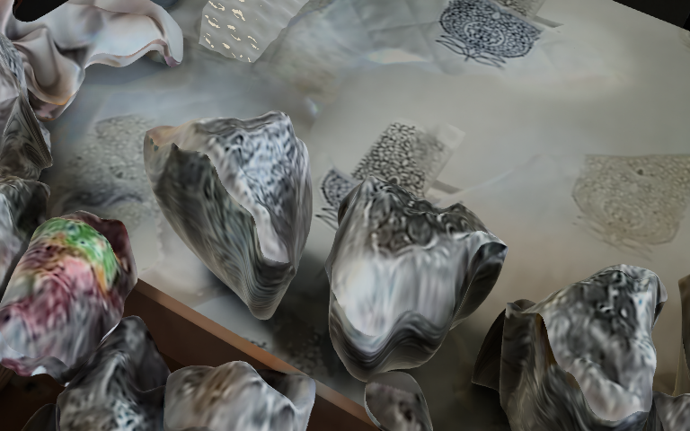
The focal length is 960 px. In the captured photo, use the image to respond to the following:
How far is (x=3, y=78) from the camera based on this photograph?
1.802 feet

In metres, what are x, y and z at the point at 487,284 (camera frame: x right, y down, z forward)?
(0.076, 0.037, 0.514)

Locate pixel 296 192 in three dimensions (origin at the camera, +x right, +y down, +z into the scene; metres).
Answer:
(-0.027, -0.013, 0.525)

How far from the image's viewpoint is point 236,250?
51.2 cm

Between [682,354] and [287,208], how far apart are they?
0.237 m

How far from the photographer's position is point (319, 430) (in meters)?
0.535

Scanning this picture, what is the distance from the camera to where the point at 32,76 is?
2.170ft

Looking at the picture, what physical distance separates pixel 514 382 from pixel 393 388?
8.5cm

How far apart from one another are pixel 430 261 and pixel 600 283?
0.083m

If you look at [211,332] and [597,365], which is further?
[211,332]

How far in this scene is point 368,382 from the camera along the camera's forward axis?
1.602 feet

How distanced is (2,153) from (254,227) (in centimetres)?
20.4

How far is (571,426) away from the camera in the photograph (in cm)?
46.3

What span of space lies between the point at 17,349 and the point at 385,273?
17.7 cm

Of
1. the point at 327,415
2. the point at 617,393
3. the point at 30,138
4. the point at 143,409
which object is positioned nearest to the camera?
the point at 617,393

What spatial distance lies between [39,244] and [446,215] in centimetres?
20.3

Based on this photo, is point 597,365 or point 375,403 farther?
point 375,403

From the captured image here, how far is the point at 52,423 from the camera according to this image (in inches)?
18.39

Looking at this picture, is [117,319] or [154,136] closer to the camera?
[117,319]

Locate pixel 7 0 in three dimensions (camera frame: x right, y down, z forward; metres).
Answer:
(-0.243, -0.155, 0.691)

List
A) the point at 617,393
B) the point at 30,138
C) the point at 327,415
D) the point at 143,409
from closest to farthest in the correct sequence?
the point at 617,393 → the point at 143,409 → the point at 327,415 → the point at 30,138

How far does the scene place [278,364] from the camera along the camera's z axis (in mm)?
512

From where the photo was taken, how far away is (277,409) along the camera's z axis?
17.46 inches
